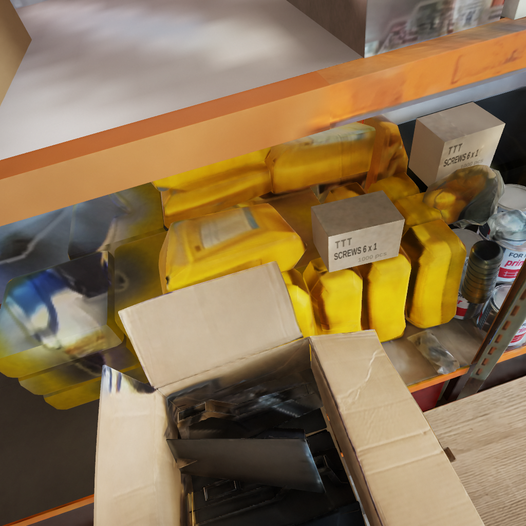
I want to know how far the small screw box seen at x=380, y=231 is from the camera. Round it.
Close to 0.72m.
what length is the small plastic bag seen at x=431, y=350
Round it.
I'd put the small plastic bag seen at x=431, y=350 at 0.12m.
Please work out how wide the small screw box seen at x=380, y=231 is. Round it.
0.19m
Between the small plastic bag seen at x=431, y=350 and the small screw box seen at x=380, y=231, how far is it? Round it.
It's about 0.38m.
